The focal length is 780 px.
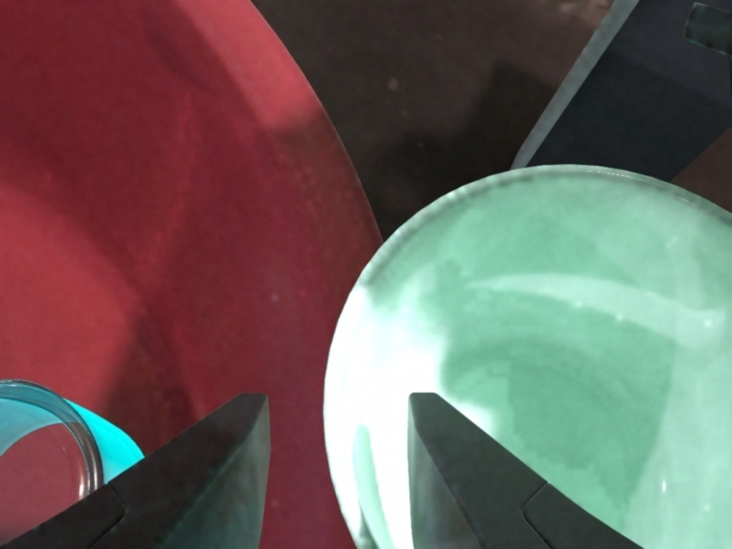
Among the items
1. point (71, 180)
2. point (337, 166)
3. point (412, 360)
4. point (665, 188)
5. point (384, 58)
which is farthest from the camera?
point (384, 58)

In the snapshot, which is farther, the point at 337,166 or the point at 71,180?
the point at 71,180

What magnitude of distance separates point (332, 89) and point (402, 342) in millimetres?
1062

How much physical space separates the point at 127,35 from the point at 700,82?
24.48 inches

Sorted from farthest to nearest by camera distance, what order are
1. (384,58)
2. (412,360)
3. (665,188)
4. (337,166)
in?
(384,58), (337,166), (412,360), (665,188)

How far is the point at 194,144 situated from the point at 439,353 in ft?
0.36

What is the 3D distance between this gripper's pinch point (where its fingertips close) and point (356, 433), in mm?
13

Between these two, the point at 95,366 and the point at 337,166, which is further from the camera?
the point at 95,366

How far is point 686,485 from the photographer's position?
0.15 metres

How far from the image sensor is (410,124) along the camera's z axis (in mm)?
1164

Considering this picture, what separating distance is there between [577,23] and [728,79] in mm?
620

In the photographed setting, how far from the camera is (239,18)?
0.651 feet

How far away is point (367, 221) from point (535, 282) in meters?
0.05

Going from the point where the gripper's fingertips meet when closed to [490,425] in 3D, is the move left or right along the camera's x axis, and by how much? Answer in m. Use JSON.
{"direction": "right", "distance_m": 0.029}

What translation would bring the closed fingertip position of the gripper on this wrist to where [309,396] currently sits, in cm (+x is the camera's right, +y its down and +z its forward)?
(-1.0, 0.7, 7.2)

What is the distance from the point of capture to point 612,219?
0.14 m

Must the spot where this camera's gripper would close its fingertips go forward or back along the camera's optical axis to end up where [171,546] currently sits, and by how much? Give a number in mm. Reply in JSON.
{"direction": "back", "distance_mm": 45}

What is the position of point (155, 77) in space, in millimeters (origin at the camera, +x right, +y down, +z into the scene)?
(-61, -57, 226)

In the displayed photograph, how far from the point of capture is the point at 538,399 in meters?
0.16

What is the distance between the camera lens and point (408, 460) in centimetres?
11.4

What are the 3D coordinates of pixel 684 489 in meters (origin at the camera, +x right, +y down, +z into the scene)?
(0.060, 0.040, 0.147)

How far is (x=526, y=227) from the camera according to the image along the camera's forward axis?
0.463 ft

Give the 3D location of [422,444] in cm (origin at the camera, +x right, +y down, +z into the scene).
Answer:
(0.7, 2.1, 9.6)

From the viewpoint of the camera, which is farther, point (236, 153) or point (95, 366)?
point (95, 366)

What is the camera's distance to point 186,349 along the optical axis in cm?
29.4

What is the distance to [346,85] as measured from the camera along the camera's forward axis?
1172 millimetres

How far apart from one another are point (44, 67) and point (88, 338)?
0.11 meters
